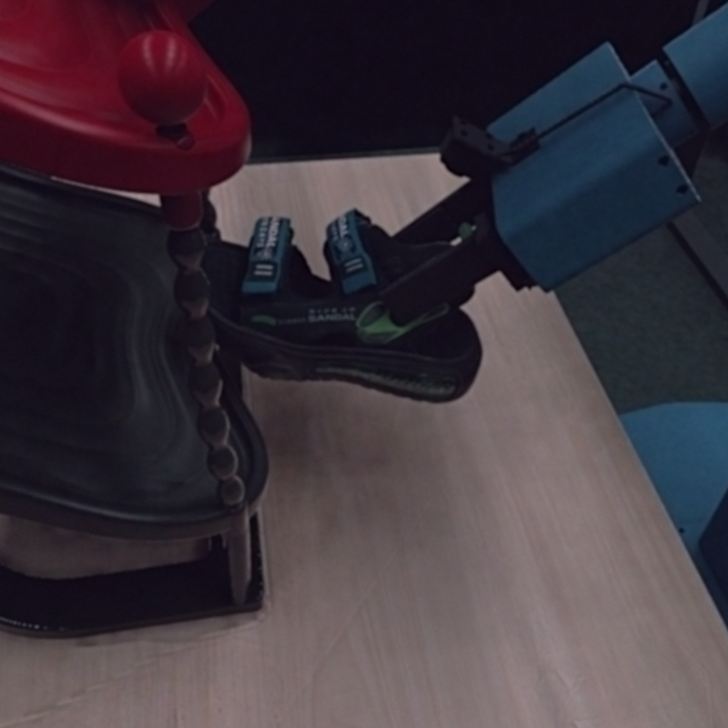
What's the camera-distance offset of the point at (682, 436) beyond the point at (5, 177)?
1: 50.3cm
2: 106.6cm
1
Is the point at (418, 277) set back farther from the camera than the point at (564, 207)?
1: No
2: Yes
2
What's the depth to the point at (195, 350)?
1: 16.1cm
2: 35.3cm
2
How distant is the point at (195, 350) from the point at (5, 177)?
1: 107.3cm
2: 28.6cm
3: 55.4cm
2
